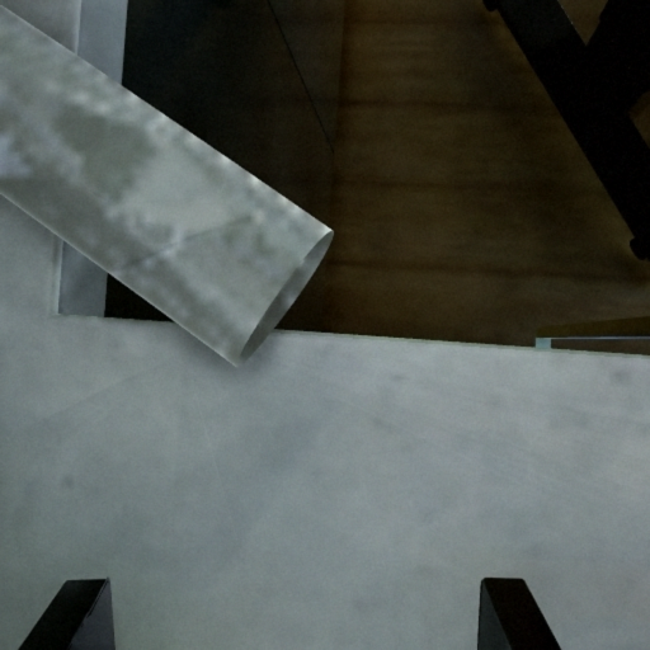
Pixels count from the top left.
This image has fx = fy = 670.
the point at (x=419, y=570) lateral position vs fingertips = Right 33 mm
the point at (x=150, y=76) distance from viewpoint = 328 mm
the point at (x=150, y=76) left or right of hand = Left
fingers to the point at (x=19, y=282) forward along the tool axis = 114 mm
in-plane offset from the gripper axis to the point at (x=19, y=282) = Left 95 mm, up 45 mm
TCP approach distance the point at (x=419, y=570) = 80 mm
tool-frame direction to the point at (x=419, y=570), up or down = Down
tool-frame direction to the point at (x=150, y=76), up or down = Up
